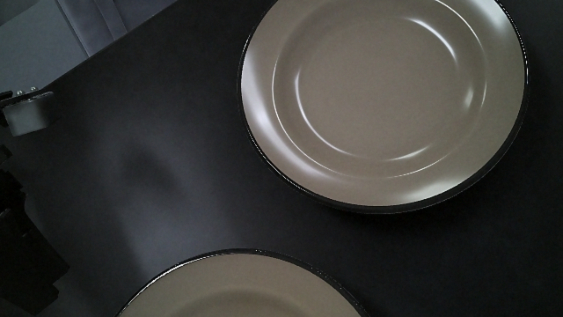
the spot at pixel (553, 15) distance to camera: 49 centimetres.
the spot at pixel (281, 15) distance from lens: 48 centimetres.
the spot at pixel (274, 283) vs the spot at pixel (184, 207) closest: The spot at pixel (274, 283).
